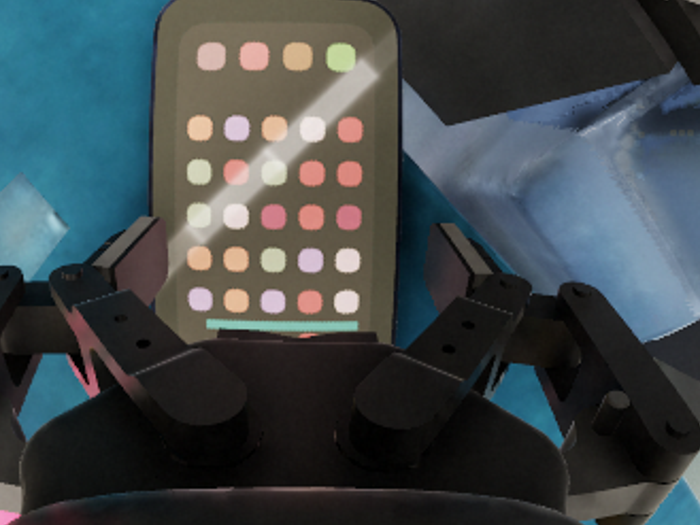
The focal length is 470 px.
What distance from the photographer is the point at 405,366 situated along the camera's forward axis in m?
0.071

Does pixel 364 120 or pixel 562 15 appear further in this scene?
pixel 562 15

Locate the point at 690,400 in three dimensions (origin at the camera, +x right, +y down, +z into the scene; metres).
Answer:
(0.417, 0.190, 0.467)

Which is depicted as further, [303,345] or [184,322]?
[184,322]

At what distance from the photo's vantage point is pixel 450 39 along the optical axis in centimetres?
31.8

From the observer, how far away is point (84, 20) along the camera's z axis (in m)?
0.133

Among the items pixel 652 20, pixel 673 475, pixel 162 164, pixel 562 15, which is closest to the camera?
pixel 673 475

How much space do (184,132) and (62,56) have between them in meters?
0.060

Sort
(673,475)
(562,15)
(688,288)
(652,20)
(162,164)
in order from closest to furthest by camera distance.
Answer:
(673,475) → (162,164) → (652,20) → (562,15) → (688,288)

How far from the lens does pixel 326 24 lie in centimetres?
13.7

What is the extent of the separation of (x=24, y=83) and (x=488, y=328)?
0.560 feet

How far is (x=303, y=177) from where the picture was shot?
146mm

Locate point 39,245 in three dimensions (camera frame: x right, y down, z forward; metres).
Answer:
(-0.114, -0.002, 0.148)

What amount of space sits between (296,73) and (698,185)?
0.962 ft

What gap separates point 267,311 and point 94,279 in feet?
0.216

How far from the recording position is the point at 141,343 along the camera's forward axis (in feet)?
0.240

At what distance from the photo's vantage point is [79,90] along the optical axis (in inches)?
5.46

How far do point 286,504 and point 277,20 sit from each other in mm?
142

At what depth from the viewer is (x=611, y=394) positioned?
0.075 meters

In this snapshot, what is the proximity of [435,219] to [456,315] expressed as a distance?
8.0 centimetres

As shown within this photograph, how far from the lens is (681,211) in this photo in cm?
30.9

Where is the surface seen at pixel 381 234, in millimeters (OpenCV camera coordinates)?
(10, -9, 153)

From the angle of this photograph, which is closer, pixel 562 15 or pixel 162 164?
pixel 162 164
